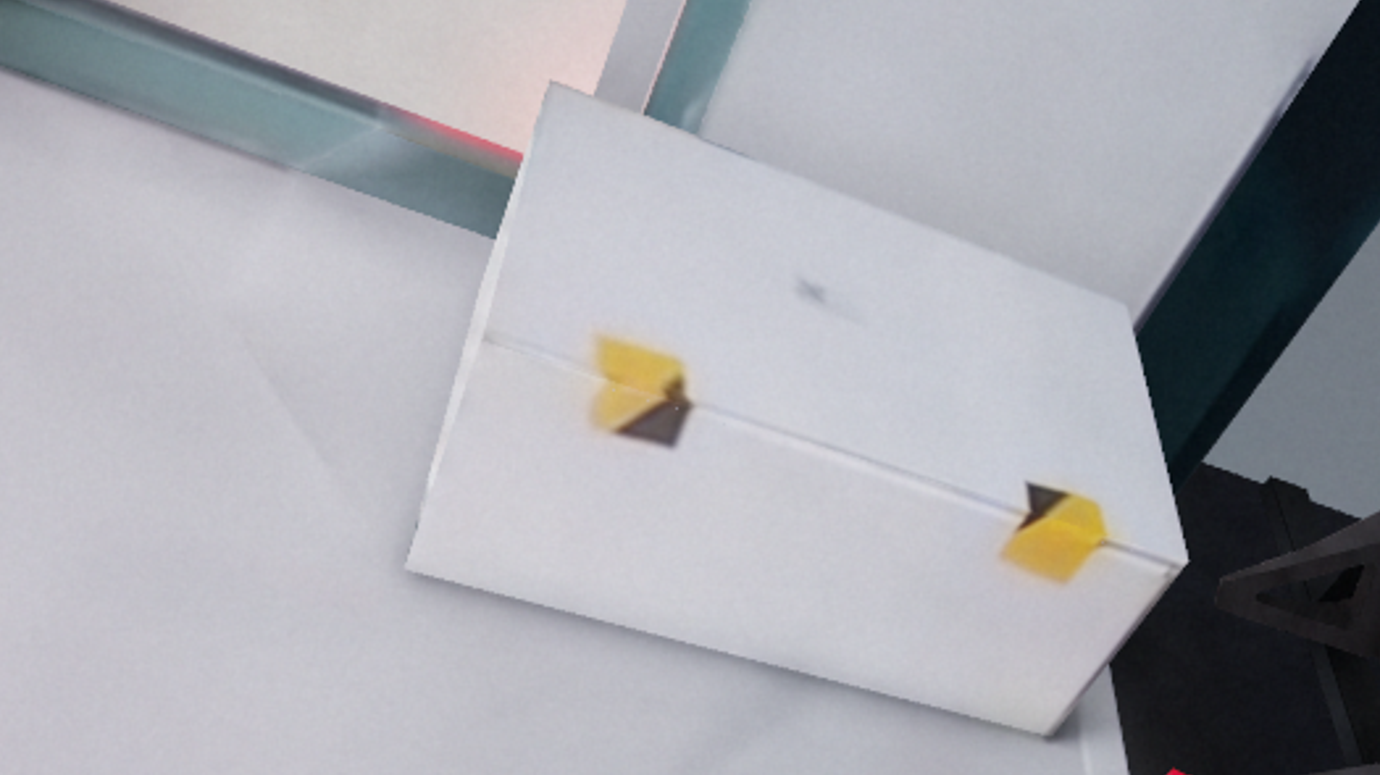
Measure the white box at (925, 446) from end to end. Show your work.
Actual span ≈ 33.8 cm
Endpoints: (470, 322), (1177, 515)
Apparent span = √((1177 - 470)² + (515 - 322)²) = 733 px
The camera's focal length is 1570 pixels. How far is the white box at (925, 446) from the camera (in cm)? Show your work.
Distance = focal length · actual span / apparent span = 1570 · 33.8 / 733 = 72.4 cm
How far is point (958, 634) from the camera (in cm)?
75.5
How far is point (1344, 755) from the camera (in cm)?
207.6
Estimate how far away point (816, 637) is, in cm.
75.1
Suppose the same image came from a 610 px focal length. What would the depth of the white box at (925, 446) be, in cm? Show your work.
Distance = focal length · actual span / apparent span = 610 · 33.8 / 733 = 28.1 cm
